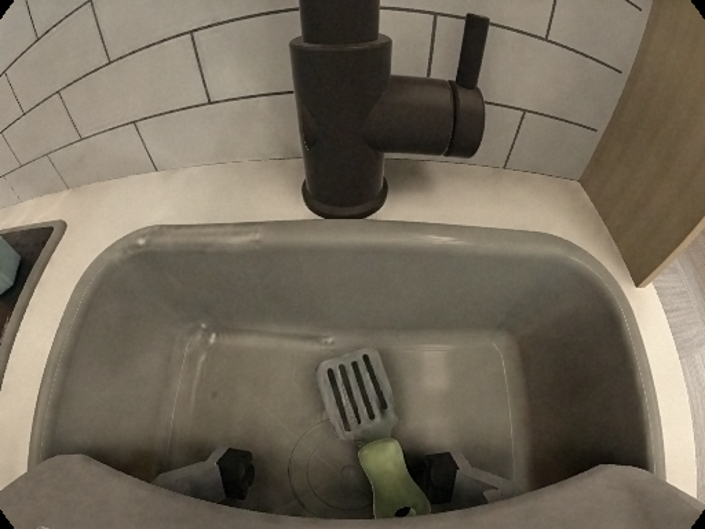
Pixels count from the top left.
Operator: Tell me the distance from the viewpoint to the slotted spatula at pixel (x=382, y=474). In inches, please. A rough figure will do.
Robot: 4
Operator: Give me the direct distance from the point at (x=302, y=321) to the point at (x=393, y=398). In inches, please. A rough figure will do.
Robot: 2
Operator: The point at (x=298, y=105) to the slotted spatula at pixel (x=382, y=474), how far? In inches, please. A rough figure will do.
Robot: 6
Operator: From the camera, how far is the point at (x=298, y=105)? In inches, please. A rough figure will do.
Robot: 3
